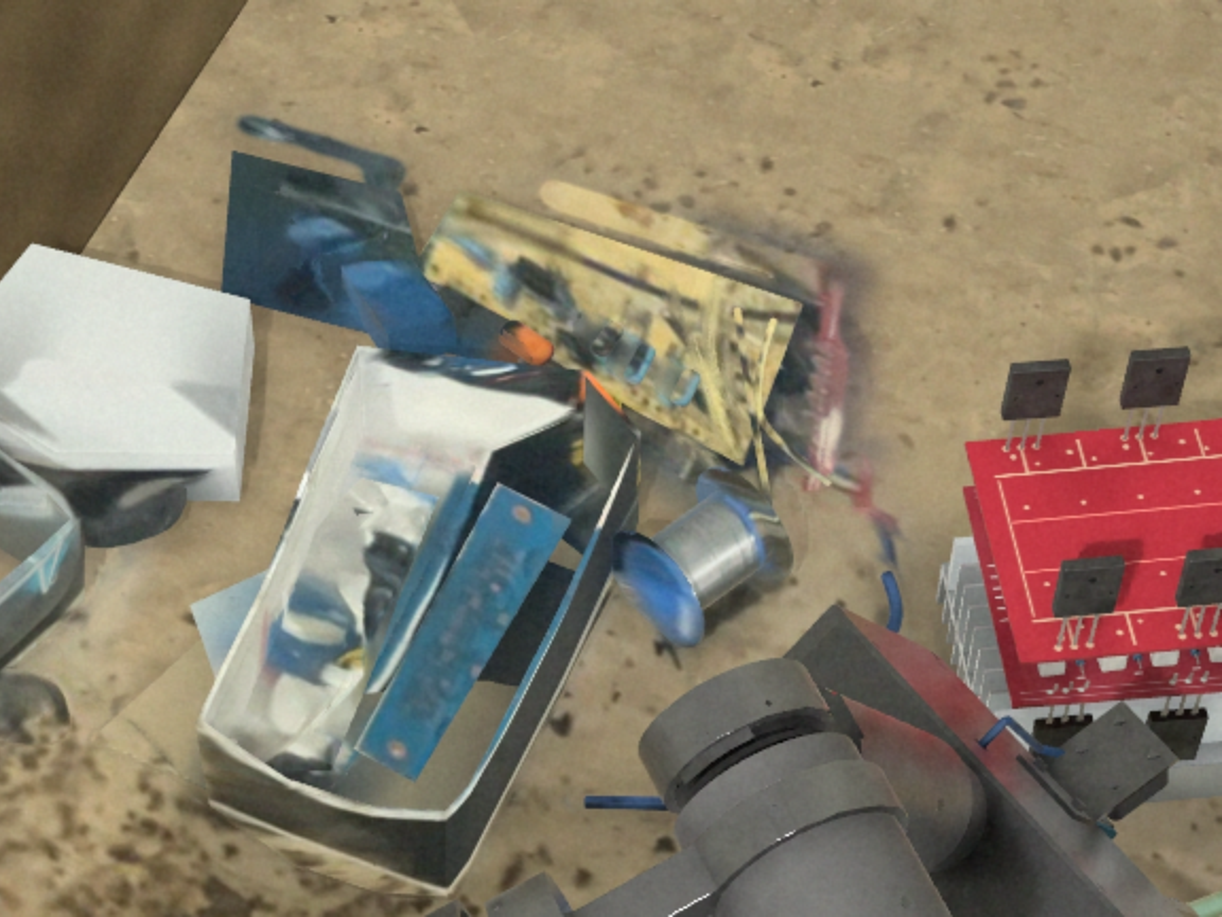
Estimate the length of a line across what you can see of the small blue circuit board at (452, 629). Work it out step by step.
Actual size ≈ 2.9 cm
Opposite edges: (426, 615), (493, 651)
Apparent size = √((493 - 426)² + (651 - 615)²) = 76 px
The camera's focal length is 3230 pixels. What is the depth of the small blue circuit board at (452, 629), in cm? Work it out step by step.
Distance = focal length · actual size / apparent size = 3230 · 2.9 / 76 = 123.2 cm
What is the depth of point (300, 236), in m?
1.355
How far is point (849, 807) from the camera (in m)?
0.826
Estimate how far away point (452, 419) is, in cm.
129.1
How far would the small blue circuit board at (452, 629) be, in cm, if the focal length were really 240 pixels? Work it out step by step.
Distance = focal length · actual size / apparent size = 240 · 2.9 / 76 = 9.2 cm
